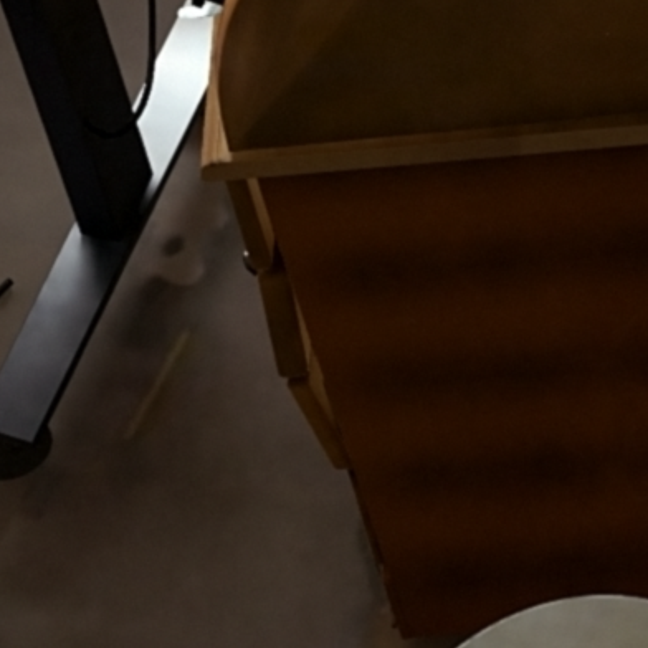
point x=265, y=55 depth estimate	344 centimeters
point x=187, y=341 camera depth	443 centimeters
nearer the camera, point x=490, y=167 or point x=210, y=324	point x=490, y=167
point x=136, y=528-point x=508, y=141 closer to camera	point x=508, y=141
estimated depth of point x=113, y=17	476 centimeters
